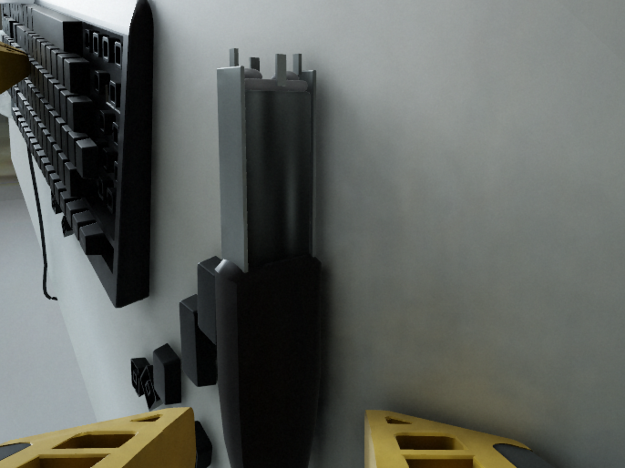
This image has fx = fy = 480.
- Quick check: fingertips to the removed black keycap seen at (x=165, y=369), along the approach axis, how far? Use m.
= 0.100
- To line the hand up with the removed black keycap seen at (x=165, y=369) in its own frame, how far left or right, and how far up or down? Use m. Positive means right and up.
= -0.061, -0.037
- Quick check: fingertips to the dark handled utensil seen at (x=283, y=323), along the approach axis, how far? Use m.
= 0.008
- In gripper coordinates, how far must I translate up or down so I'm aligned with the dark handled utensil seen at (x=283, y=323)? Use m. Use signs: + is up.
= 0.024
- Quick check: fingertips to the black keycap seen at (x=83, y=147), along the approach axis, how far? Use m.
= 0.140
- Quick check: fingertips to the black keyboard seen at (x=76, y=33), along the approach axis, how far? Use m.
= 0.172
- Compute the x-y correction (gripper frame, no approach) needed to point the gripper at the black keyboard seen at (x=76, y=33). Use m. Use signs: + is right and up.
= -0.128, 0.119
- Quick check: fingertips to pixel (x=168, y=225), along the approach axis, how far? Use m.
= 0.110
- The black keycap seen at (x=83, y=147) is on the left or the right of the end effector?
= left
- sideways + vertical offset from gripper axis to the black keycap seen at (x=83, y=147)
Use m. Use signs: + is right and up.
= -0.112, 0.059
